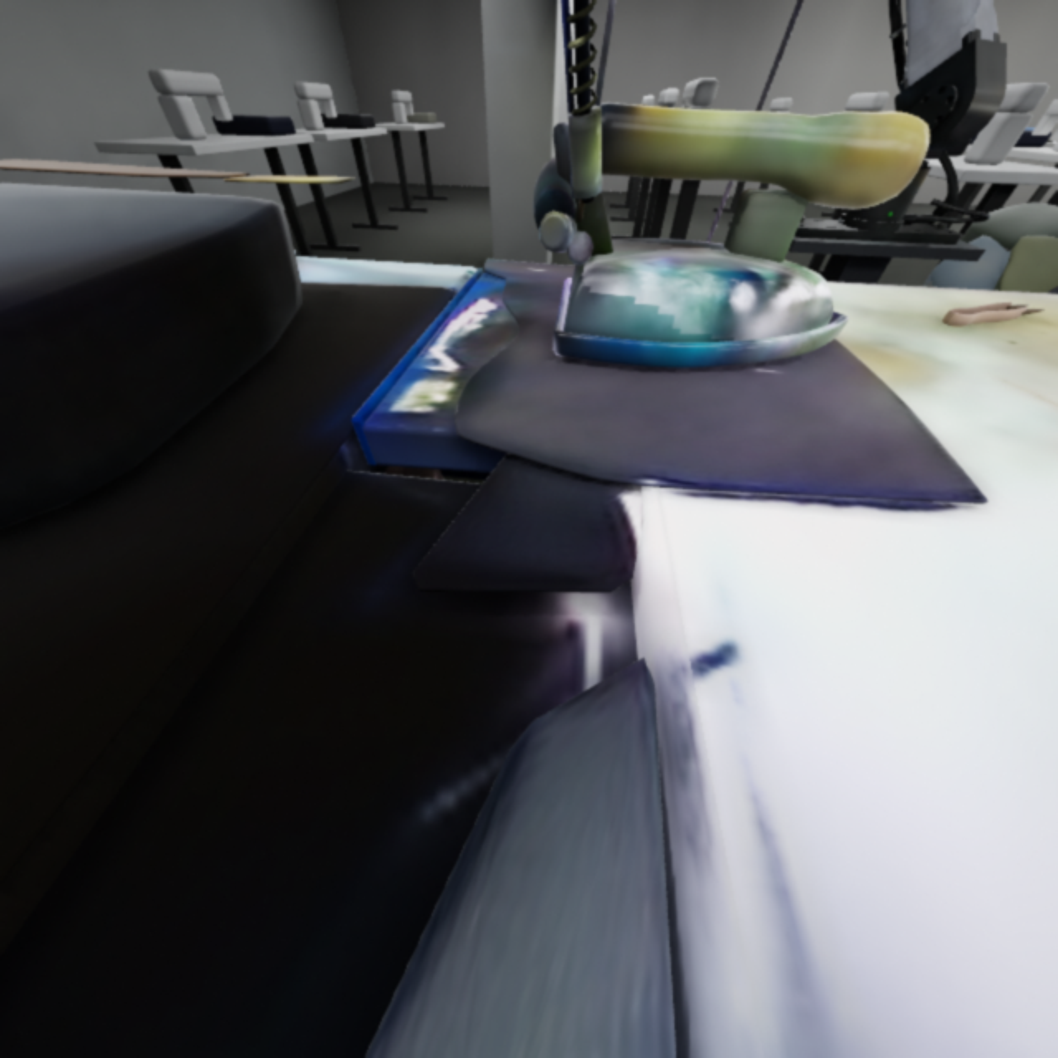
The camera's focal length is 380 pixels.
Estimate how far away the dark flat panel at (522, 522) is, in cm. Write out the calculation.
True span ~ 8.6 cm
Edge pixels: (453, 522), (642, 524)
Apparent span = sqrt((642 - 453)**2 + (524 - 522)**2) = 189 px
Depth = focal length * true span / apparent span = 380 * 8.6 / 189 = 17.3 cm
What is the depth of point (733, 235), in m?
0.257
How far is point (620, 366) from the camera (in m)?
0.268
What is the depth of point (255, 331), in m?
0.256
